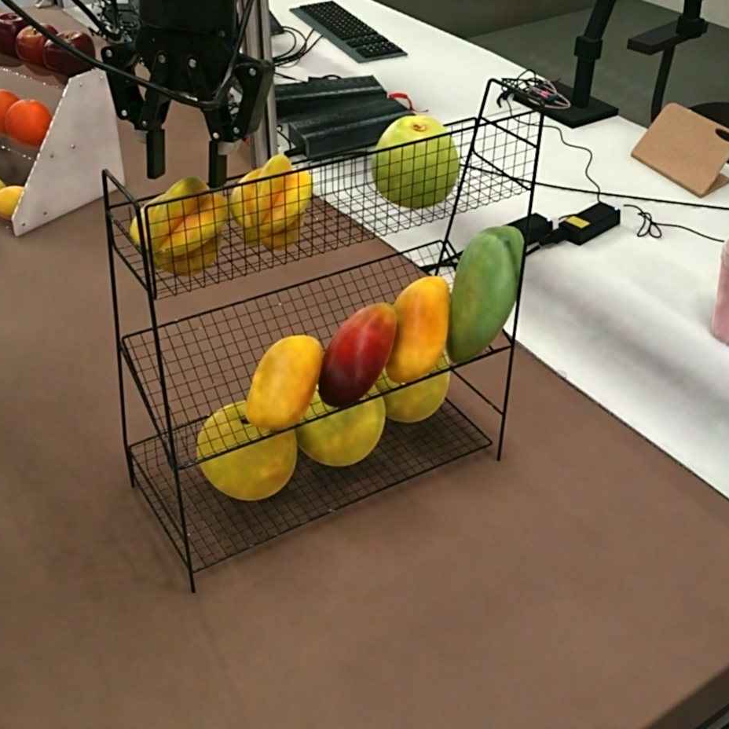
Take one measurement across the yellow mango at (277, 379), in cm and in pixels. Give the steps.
Physical size: about 6.4 cm
Edge pixels: (255, 373), (314, 390)
Size in the image = sqrt((314 - 255)^2 + (390 - 373)^2) = 61 px
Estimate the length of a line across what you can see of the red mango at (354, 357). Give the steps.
Physical size: about 12.1 cm
Edge pixels: (330, 406), (383, 302)
Size in the image = sqrt((383 - 330)^2 + (406 - 302)^2) = 117 px
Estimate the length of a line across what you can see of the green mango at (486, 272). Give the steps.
Physical size: about 14.0 cm
Edge pixels: (475, 357), (493, 226)
Size in the image = sqrt((493 - 475)^2 + (357 - 226)^2) = 132 px
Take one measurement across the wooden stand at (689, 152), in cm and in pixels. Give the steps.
Physical size: about 13.1 cm
Edge pixels: (672, 181), (709, 120)
Size in the image = sqrt((709 - 672)^2 + (181 - 120)^2) = 71 px
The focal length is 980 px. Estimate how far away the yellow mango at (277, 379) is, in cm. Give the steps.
Distance from the camera = focal length * physical size / size in the image = 980 * 6.4 / 61 = 102.8 cm
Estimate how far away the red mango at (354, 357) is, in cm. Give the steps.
Distance from the camera = focal length * physical size / size in the image = 980 * 12.1 / 117 = 101.4 cm
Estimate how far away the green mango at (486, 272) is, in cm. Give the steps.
Distance from the camera = focal length * physical size / size in the image = 980 * 14.0 / 132 = 103.9 cm
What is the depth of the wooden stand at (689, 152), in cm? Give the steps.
Distance from the camera = focal length * physical size / size in the image = 980 * 13.1 / 71 = 180.8 cm
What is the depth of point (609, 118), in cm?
201.8
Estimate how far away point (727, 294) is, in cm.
133.4
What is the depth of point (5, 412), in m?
1.24
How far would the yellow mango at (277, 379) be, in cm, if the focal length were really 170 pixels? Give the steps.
Distance from the camera = focal length * physical size / size in the image = 170 * 6.4 / 61 = 17.8 cm
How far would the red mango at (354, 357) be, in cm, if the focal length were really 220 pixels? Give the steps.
Distance from the camera = focal length * physical size / size in the image = 220 * 12.1 / 117 = 22.8 cm
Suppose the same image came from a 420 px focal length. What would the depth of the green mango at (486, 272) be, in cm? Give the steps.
Distance from the camera = focal length * physical size / size in the image = 420 * 14.0 / 132 = 44.5 cm
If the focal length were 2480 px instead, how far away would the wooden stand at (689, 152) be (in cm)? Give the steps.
Distance from the camera = focal length * physical size / size in the image = 2480 * 13.1 / 71 = 457.6 cm
